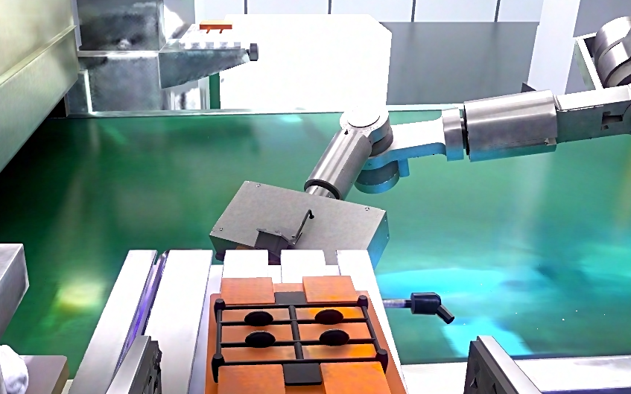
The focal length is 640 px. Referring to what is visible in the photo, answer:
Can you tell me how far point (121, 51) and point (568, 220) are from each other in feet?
3.694

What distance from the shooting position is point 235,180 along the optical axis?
1112mm

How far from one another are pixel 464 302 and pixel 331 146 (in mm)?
245

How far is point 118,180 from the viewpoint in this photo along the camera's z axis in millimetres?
1098

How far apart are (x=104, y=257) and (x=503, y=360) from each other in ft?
2.492

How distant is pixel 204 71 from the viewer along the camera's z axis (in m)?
1.573

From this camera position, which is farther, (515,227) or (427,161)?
(427,161)

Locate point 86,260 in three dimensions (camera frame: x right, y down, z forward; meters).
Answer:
(-0.306, 0.084, 0.828)

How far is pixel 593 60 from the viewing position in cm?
180.2

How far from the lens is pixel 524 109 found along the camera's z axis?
0.727 m

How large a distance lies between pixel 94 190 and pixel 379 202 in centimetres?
47.6

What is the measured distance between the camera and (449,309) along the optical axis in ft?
2.458

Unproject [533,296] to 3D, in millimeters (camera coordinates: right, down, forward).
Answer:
(260, 120, 784)

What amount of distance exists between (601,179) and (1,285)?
1106mm

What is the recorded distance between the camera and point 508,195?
42.55 inches

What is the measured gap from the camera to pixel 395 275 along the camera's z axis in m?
0.820

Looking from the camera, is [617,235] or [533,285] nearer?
[533,285]

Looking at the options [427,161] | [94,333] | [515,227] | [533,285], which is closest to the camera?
[94,333]

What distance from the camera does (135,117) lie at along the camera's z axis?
1.469 m

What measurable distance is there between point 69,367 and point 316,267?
0.377m

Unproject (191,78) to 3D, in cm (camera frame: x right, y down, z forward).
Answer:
(-30.8, -29.3, 157.8)

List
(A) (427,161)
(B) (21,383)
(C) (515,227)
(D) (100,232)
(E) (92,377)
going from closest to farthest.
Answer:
(E) (92,377), (B) (21,383), (D) (100,232), (C) (515,227), (A) (427,161)
